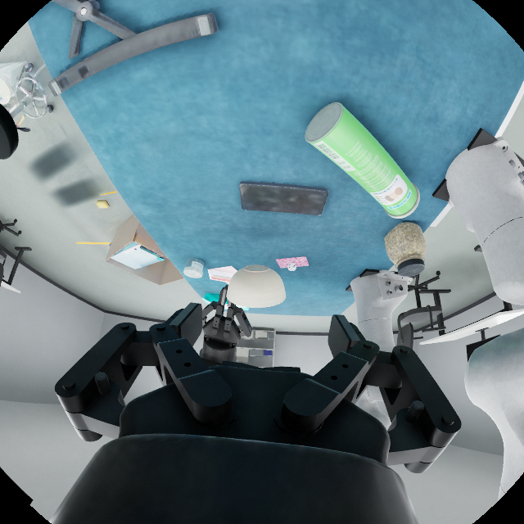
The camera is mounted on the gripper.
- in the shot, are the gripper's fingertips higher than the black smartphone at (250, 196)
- No.
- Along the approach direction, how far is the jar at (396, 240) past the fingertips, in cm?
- 31 centimeters.
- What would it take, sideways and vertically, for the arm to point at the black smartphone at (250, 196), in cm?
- Left by 4 centimeters, up by 11 centimeters.
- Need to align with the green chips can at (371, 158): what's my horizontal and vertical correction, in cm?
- Right by 12 centimeters, up by 15 centimeters.
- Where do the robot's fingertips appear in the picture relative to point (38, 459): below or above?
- The robot's fingertips appear above point (38, 459) in the picture.
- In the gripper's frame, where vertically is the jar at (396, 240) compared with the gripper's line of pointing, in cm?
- Up by 3 centimeters.
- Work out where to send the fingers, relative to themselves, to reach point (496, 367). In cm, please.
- Right by 30 centimeters, down by 10 centimeters, forward by 1 centimeter.
